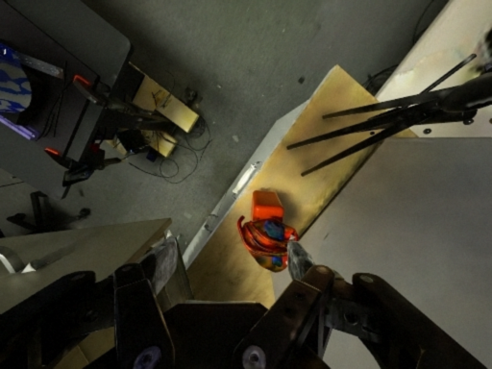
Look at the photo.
Q1. State the lateral offset of the spot at pixel (374,228) with respect to the gripper tips. I need it in cm.
A1. 19.2 cm to the right

Q2. Where does the spot at pixel (403,204) sit, left or right, with respect to the gripper?
A2. right

Q3. How far in front of the end effector tip, along its axis, is the counter drawer seen at (241,183) (cm)?
A3. around 32.2 cm

Q4. how much left or right till im lined up with the spot at pixel (275,289)
I need it in cm.
A4. 7.3 cm to the right

Q5. How far past the fingertips, in the pointing direction, is the spot at pixel (374,228) (cm)?
A5. around 8.8 cm

